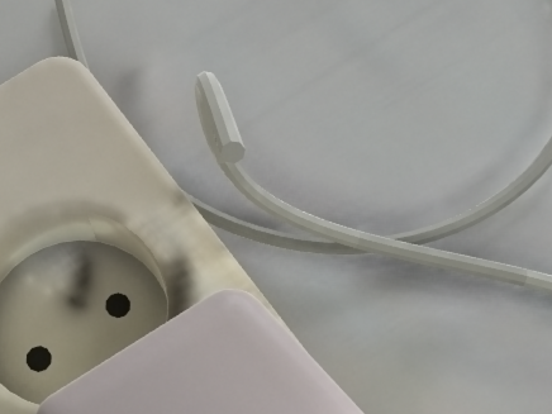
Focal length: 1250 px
What's the distance from my viewpoint to the surface at column 39, row 201? Estimated at 23.8 cm.
For my depth test, please say which of the surface at column 75, row 279 and the surface at column 114, row 372 is the farther object. Looks like the surface at column 75, row 279.
Which object lies further away from the lens, the surface at column 451, row 262 or the surface at column 131, row 413? The surface at column 451, row 262 is the farther one.
Work out which of the surface at column 417, row 261 and the surface at column 152, row 384 is closer to the camera. The nearer one is the surface at column 152, row 384.
Distance between the surface at column 451, row 262 and the surface at column 39, row 201 please Roughly 8.5 cm in a straight line.
